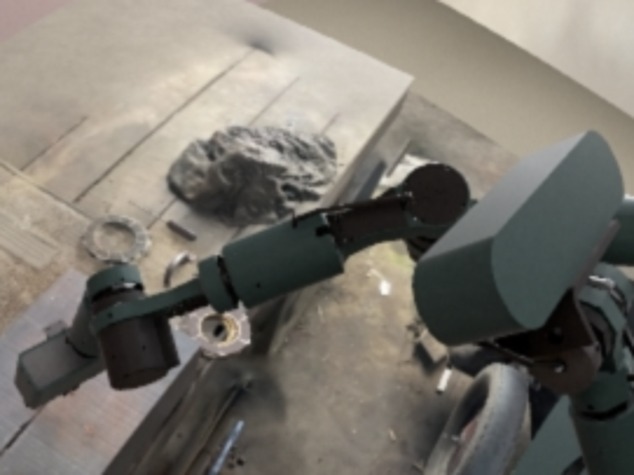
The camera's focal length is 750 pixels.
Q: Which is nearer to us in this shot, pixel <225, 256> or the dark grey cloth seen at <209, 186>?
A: Pixel <225, 256>.
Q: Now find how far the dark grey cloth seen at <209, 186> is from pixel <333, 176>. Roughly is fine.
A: Approximately 28 centimeters.
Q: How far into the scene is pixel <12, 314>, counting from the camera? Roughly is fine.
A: Approximately 106 centimeters.
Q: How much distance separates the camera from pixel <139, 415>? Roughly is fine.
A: Approximately 90 centimeters.
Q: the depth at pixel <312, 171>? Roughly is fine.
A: Approximately 146 centimeters.
